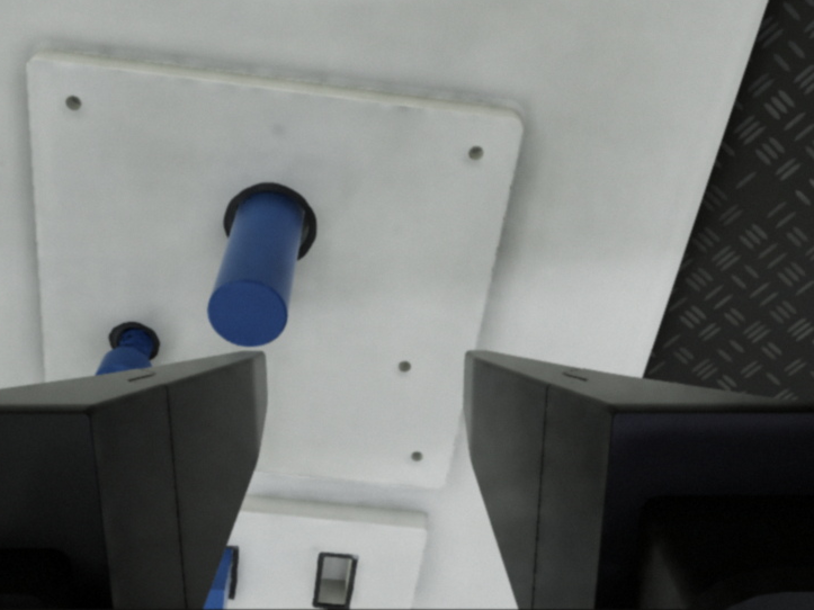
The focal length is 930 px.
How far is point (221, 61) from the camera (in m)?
0.209
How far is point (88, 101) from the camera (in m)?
0.205
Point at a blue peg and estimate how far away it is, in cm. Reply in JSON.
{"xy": [271, 247], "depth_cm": 19.6}
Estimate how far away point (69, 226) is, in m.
0.221
